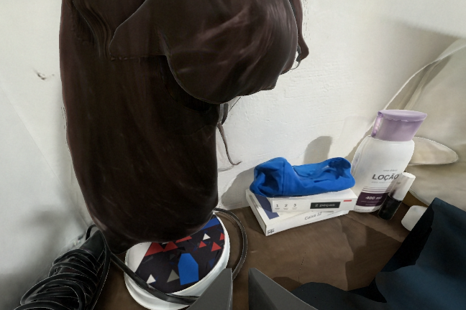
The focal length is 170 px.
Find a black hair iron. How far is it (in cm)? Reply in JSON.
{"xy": [69, 282], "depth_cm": 16.5}
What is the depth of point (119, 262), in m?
0.212
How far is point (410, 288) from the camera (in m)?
0.181
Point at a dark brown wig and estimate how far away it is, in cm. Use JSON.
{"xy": [176, 73], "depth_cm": 9.8}
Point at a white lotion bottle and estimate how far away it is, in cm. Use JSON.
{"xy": [370, 161], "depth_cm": 27.0}
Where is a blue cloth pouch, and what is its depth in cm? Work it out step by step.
Pixel: (280, 183)
Endpoints: (254, 177), (353, 177)
Size in the image = 353 - 254 = 99 px
True size ≈ 15.6 cm
Depth = focal length · true size / size in the image = 170 · 15.6 / 99 = 26.8 cm
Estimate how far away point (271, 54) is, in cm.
10.8
